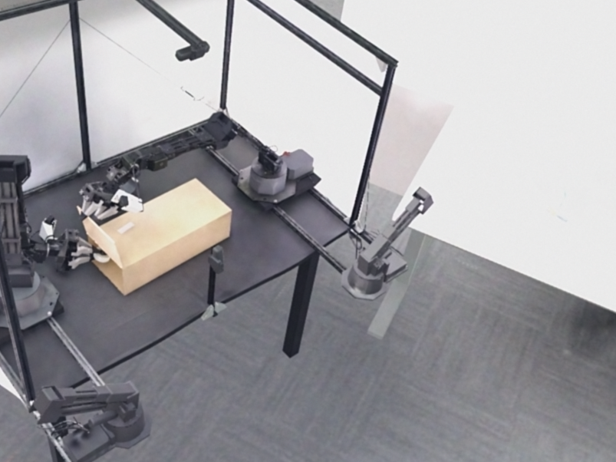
<question>Which is further into the scene, the point at (169, 308) or the point at (311, 222)? Tell me briefly.</question>
<answer>I think the point at (311, 222).</answer>
<question>Which is further into the scene, the point at (354, 211) or the point at (26, 316)? Tell me briefly.</question>
<answer>I think the point at (354, 211).</answer>
<question>Which is further into the scene, the point at (313, 184) or the point at (149, 292)? Tell me briefly.</question>
<answer>I think the point at (313, 184).</answer>
<question>Let me know the depth of the light tan box near (177, 219). I need it in feet. Tell me briefly.</question>
<answer>Around 7.7 ft.</answer>
<question>Depth reading at the point at (344, 229) (feet)? Tell me briefly.</question>
<answer>The depth is 8.5 ft.</answer>
<question>What is the direct line distance between the light tan box near (177, 219) and the point at (311, 222) (feet)? Tell me briefly.</question>
<answer>Around 1.6 ft.</answer>
